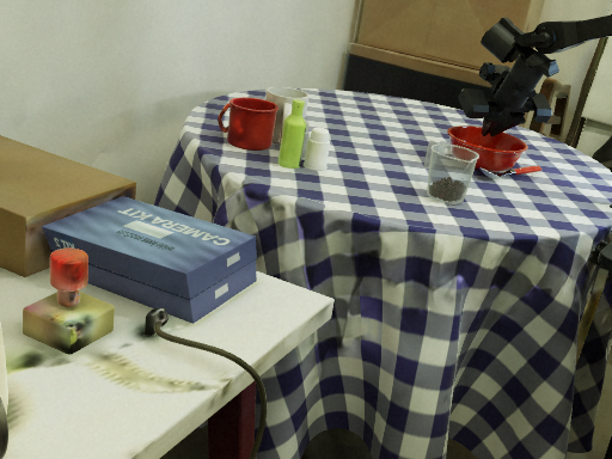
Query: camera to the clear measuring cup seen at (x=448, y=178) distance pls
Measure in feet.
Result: 4.8ft
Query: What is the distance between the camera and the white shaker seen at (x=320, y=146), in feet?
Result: 5.0ft
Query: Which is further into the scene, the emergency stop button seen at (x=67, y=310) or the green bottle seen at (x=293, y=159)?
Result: The green bottle
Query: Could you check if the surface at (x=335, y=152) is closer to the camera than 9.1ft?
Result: Yes
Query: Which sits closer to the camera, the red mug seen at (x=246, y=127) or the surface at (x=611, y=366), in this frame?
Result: The red mug seen at (x=246, y=127)
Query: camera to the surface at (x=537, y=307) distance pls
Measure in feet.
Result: 4.7ft
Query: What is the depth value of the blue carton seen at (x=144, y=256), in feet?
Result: 3.2ft
